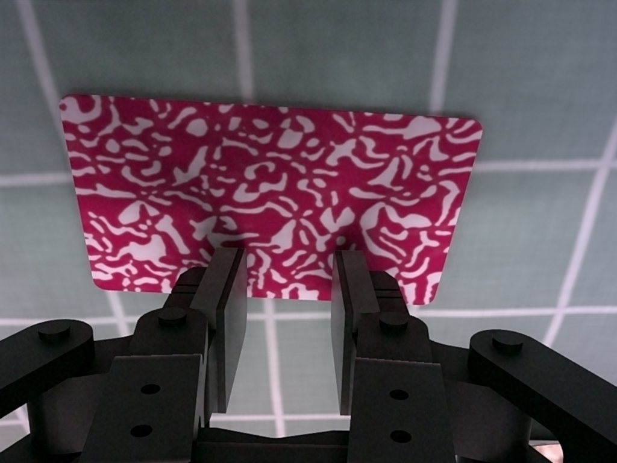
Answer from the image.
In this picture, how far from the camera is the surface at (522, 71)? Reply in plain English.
The camera depth at the surface at (522, 71) is 132 mm.
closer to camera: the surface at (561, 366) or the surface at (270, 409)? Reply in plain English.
For the surface at (561, 366) versus the surface at (270, 409), closer to the camera is the surface at (561, 366).
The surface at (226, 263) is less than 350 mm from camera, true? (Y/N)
Y.
